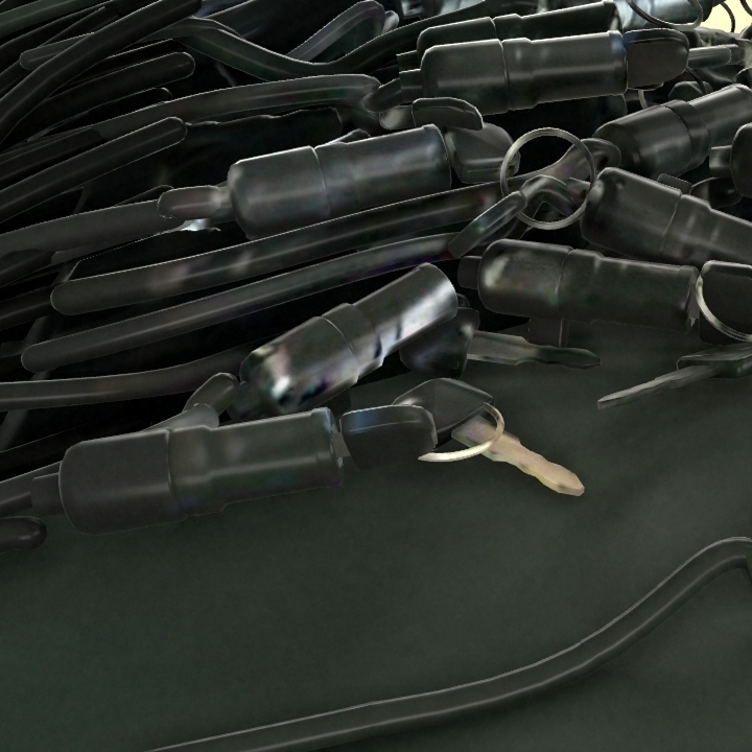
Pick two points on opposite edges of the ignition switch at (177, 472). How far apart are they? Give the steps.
Physical size ≈ 6.4 cm
Opposite edges: (31, 498), (334, 446)
Size in pixels = √((334 - 31)² + (498 - 446)²) = 307 px
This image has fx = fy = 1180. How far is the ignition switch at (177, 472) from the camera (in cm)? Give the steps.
Distance = focal length × physical size / size in pixels = 1180 × 6.4 / 307 = 24.6 cm
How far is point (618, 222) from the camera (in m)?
0.307
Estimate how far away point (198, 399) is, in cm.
26.6
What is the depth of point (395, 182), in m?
0.309
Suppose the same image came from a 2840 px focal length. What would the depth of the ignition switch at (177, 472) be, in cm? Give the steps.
Distance = focal length × physical size / size in pixels = 2840 × 6.4 / 307 = 59.2 cm
